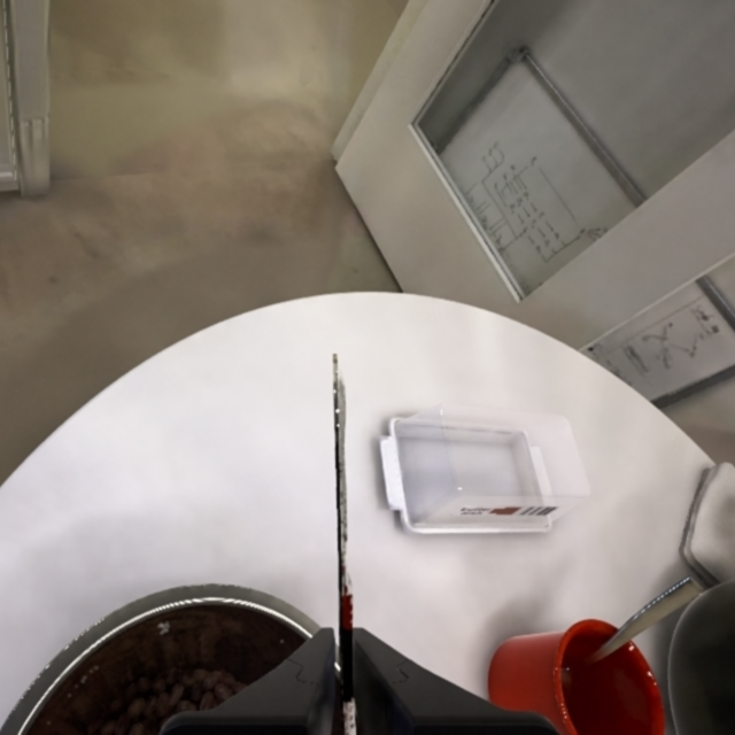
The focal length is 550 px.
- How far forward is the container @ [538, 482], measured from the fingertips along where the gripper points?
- 25.3 cm in the pointing direction.
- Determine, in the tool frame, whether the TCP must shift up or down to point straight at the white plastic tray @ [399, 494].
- It's down.
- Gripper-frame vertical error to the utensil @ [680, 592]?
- You'd move 9.0 cm down.
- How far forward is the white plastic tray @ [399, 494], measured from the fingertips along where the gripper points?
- 26.8 cm in the pointing direction.
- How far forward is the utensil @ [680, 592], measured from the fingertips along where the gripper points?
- 18.6 cm in the pointing direction.
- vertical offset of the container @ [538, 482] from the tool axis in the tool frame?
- Shift 3.7 cm down.
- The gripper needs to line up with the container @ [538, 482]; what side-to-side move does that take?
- Approximately 16.5 cm right.
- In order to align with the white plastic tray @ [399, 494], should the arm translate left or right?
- For the white plastic tray @ [399, 494], it's right.
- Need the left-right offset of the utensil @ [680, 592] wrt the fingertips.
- 23.7 cm right.
